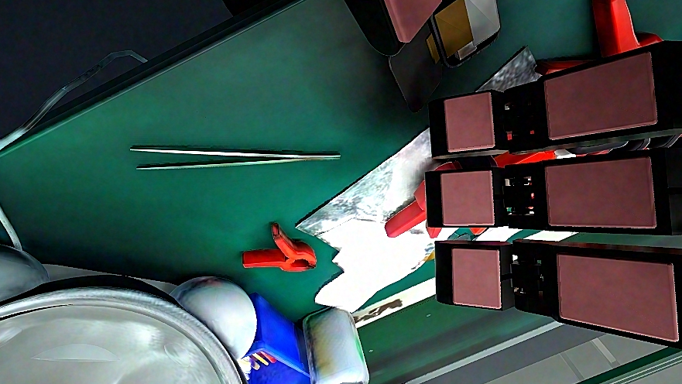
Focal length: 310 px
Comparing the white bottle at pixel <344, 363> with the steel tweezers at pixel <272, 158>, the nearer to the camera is the steel tweezers.
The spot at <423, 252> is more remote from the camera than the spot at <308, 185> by 9 cm.
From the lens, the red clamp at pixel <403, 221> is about 24 cm away.
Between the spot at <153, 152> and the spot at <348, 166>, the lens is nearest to the spot at <153, 152>.
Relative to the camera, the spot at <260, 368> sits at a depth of 37 cm.
